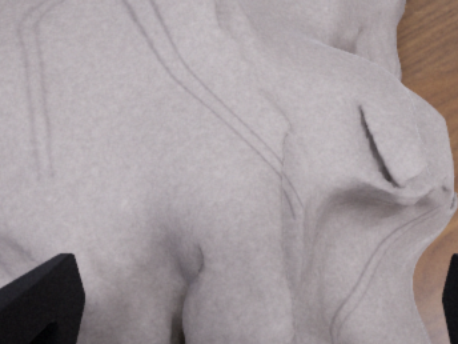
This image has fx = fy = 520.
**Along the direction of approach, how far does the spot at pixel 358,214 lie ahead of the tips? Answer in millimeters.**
95 millimeters

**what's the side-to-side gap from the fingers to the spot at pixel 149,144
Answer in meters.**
left: 0.04 meters

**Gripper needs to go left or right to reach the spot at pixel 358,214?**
right

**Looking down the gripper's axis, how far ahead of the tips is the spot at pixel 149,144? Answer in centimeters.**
7 centimeters

